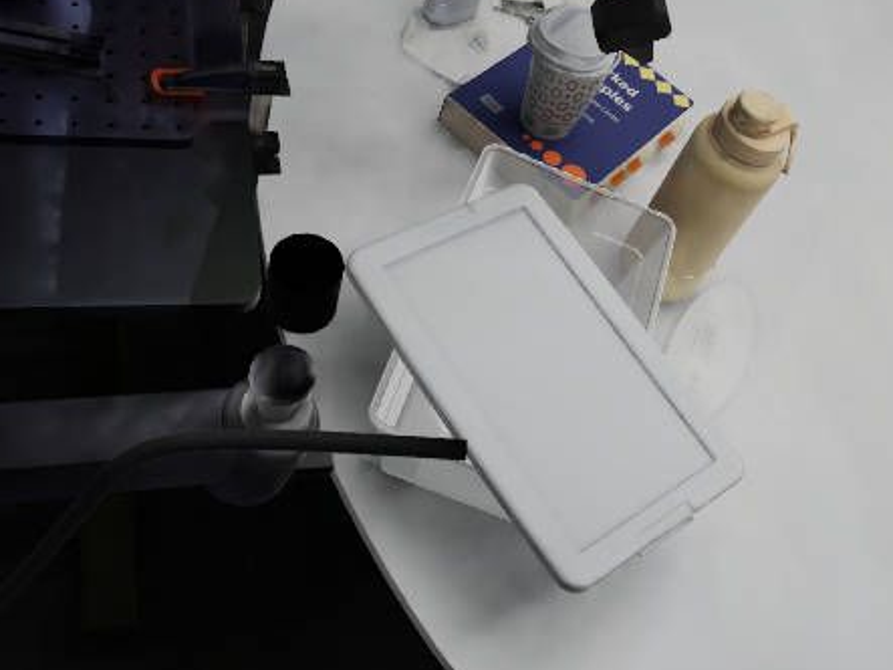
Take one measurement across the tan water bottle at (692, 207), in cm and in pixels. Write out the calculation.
True span ≈ 8.6 cm
Edges: (661, 185), (733, 236)
Span in the image = √((733 − 661)² + (236 − 185)²) = 88 px
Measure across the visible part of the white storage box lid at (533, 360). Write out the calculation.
True span ≈ 33.3 cm
Edges: (432, 218), (662, 540)
Span in the image = √((662 − 432)² + (540 − 218)²) = 396 px
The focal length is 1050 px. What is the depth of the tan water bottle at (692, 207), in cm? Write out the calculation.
Distance = focal length × true span ÷ span in the image = 1050 × 8.6 ÷ 88 = 102.6 cm
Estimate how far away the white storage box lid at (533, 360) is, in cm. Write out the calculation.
Distance = focal length × true span ÷ span in the image = 1050 × 33.3 ÷ 396 = 88.3 cm
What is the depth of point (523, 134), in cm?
111.3
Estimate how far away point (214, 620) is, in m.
1.507
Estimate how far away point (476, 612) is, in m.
0.875
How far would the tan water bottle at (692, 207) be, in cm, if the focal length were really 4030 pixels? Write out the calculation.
Distance = focal length × true span ÷ span in the image = 4030 × 8.6 ÷ 88 = 393.8 cm
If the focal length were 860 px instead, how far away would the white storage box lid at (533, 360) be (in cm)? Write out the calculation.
Distance = focal length × true span ÷ span in the image = 860 × 33.3 ÷ 396 = 72.3 cm
